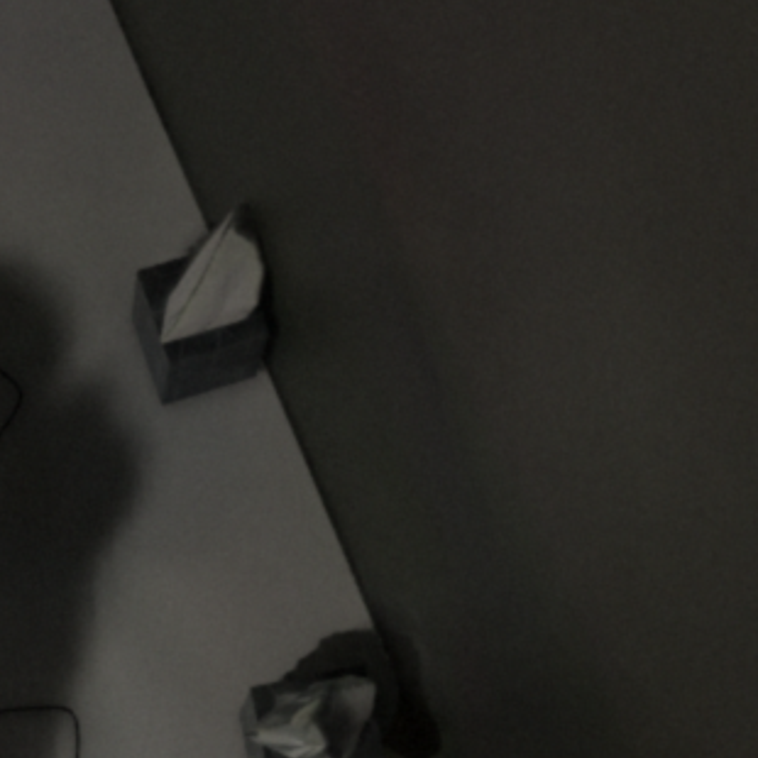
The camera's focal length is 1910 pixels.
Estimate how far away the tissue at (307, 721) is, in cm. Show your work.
True span: about 7.8 cm
Opposite edges: (292, 757), (326, 680)
Span in pixels = sqrt((326 - 292)^2 + (757 - 680)^2) = 84 px
Depth = focal length * true span / span in pixels = 1910 * 7.8 / 84 = 177.4 cm
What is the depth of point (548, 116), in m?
1.22
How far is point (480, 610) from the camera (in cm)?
167.8
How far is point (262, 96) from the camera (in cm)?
184.8
